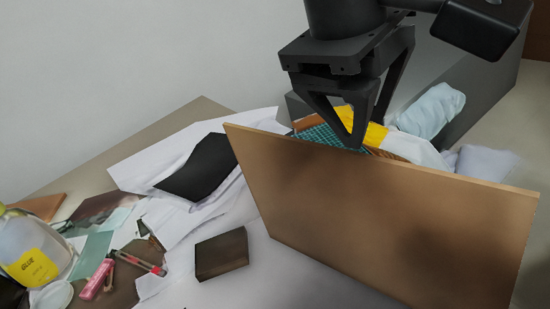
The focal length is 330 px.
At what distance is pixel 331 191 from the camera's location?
39.5 centimetres

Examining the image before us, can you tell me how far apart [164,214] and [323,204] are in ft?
1.28

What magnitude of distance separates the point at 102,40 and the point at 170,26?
0.24 m

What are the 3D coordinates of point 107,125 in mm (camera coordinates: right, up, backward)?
(-615, 107, -1230)

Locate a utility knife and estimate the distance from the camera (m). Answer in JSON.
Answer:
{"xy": [161, 274], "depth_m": 0.590}

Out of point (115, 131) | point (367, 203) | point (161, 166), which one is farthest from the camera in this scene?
point (115, 131)

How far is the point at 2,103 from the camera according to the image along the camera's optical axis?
1016mm

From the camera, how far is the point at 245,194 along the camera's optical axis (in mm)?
670

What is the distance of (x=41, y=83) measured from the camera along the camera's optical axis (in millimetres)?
1058

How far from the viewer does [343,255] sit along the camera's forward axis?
47.7 cm

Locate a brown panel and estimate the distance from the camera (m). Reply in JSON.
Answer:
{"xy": [346, 214], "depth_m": 0.405}

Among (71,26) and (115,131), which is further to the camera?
(115,131)

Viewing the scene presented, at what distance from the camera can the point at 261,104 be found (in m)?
1.64

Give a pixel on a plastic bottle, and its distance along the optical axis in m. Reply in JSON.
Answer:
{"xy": [41, 258], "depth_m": 0.622}

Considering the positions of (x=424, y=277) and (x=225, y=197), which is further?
(x=225, y=197)

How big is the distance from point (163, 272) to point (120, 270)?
10.4cm

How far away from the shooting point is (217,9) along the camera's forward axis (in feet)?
4.37

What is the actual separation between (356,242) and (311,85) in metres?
0.26

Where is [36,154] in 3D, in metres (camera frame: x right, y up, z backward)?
(-0.800, -0.001, -1.121)

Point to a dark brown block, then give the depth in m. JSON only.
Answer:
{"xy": [220, 258], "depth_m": 0.566}

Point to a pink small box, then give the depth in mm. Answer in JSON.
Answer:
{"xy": [107, 262], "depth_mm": 638}

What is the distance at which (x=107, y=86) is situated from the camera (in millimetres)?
1182
